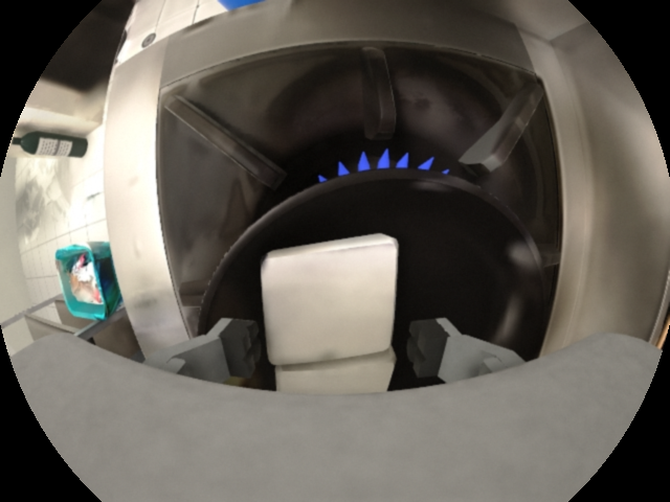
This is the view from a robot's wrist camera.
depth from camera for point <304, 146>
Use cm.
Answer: 14.7 centimetres
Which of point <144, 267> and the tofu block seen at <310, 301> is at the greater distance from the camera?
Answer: point <144, 267>
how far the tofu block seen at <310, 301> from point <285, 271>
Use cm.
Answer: 1.5 centimetres
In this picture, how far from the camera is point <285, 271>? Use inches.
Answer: 3.4 inches
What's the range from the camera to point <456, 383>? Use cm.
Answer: 3.9 centimetres
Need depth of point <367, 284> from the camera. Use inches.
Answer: 3.4 inches
